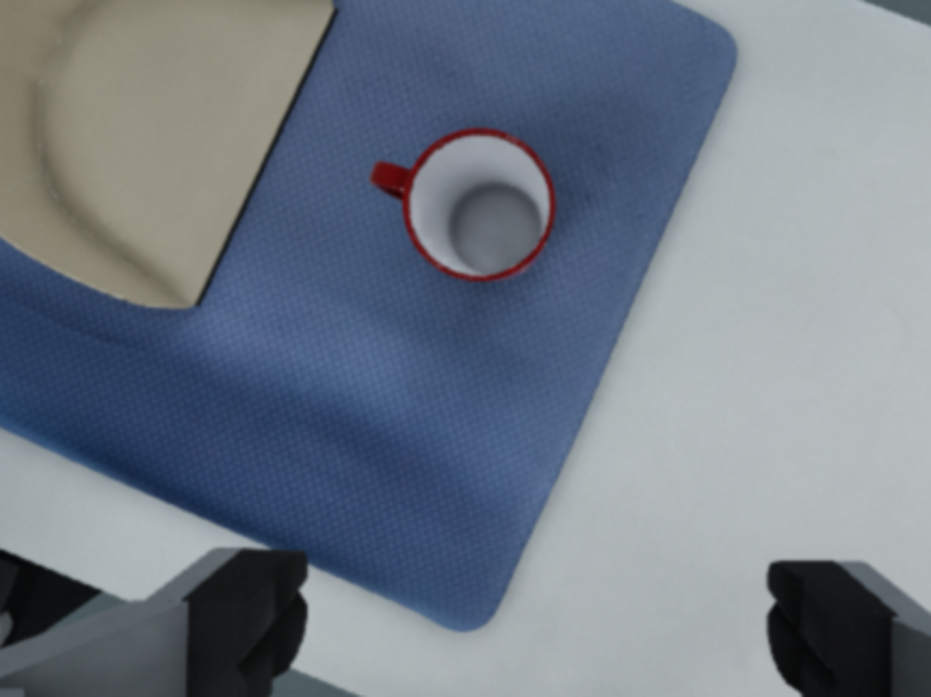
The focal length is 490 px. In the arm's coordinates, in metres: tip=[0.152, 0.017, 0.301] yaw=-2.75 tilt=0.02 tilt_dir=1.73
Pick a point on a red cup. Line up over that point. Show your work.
Red cup: pixel (503, 187)
Spot straight below the gripper: (538, 372)
Offset right in the picture: about -0.024 m
Offset up in the picture: about 0.117 m
Picture right, in the arm's axes = (cos(yaw), sin(yaw)) = (cos(-2.75), sin(-2.75)) = (-0.924, -0.382)
Picture up, in the arm's axes = (-sin(yaw), cos(yaw)) = (0.382, -0.924)
Move = offset right * picture right + offset up * picture up = -0.024 * (-0.924, -0.382) + 0.117 * (0.382, -0.924) = (0.067, -0.099) m
Goal = tip + move = (0.152, 0.017) + (0.067, -0.099) = (0.219, -0.082) m
Distance to move = sqrt(0.067^2 + (-0.099)^2) = 0.120 m
Lined up to begin with (within 0.02 m)? 0.120 >= 0.02, so no
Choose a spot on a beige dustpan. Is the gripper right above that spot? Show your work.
Beige dustpan: pixel (70, 102)
Spot straight below the gripper: (538, 372)
Offset right in the picture: about -0.306 m
Offset up in the picture: about 0.170 m
Picture right, in the arm's axes = (cos(yaw), sin(yaw)) = (cos(-2.75), sin(-2.75)) = (-0.924, -0.382)
Picture up, in the arm's axes = (-sin(yaw), cos(yaw)) = (0.382, -0.924)
Move = offset right * picture right + offset up * picture up = -0.306 * (-0.924, -0.382) + 0.170 * (0.382, -0.924) = (0.348, -0.040) m
Goal = tip + move = (0.152, 0.017) + (0.348, -0.040) = (0.500, -0.023) m
Distance to move = sqrt(0.348^2 + (-0.040)^2) = 0.350 m
Lined up (within 0.02 m)? 0.350 >= 0.02, so no
